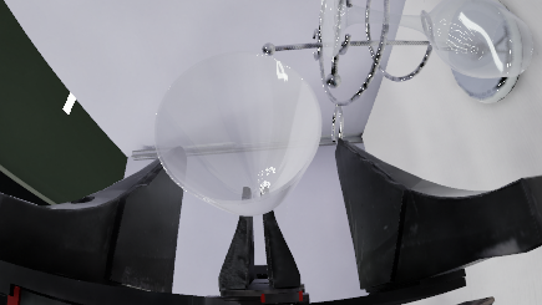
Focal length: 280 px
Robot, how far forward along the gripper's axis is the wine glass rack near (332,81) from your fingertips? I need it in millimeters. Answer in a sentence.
For the fingertips to be even with the wine glass rack near (332,81), the arm must advance 89 mm.

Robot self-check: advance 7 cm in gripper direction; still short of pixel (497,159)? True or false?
False

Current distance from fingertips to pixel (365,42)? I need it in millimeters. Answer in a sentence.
The straight-line distance between the gripper tips and pixel (365,42) is 207 mm.

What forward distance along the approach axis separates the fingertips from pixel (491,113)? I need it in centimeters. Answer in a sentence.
In the pointing direction, the distance still to close between the jaws and pixel (491,113) is 11.0 cm.

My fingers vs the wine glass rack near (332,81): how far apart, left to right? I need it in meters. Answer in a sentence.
The side-to-side move that centers the gripper on the wine glass rack near (332,81) is 0.064 m to the right.

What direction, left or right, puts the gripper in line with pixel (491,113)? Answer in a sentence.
Relative to my fingers, pixel (491,113) is on my right.

